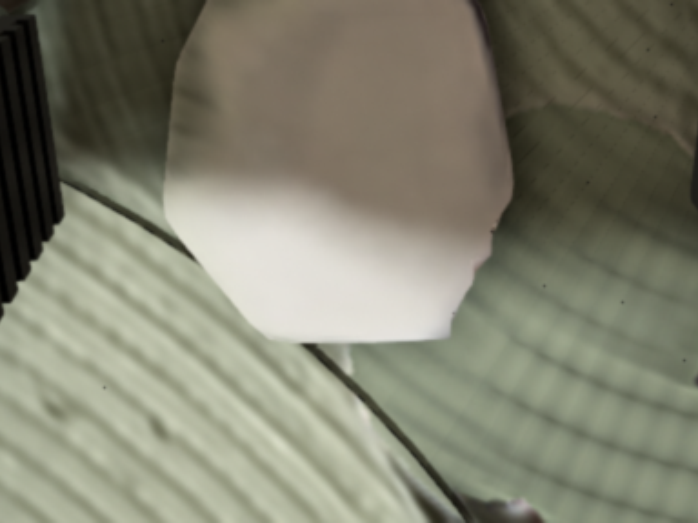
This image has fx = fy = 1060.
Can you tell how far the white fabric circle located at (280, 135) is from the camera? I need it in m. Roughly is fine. 0.14 metres.
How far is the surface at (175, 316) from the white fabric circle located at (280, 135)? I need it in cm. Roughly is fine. 3 centimetres.
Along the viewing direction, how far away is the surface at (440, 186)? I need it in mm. 141 millimetres.
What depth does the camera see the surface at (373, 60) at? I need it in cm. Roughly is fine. 14 centimetres.
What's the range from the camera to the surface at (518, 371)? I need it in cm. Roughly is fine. 15 centimetres.
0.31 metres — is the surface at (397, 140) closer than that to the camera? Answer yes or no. Yes.
